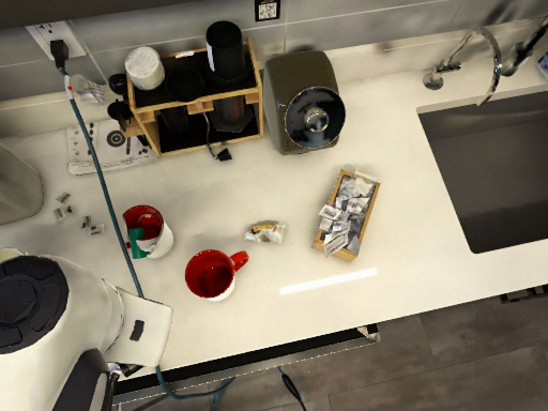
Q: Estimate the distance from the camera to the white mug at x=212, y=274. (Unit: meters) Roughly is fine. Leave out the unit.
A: 0.82
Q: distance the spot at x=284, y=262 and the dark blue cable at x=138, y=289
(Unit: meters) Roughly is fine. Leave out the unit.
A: 0.30
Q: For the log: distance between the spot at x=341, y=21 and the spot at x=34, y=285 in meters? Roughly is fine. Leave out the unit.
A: 0.78
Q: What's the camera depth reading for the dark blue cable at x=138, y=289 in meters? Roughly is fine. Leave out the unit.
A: 0.74
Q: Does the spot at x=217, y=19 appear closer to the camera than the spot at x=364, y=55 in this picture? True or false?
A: true
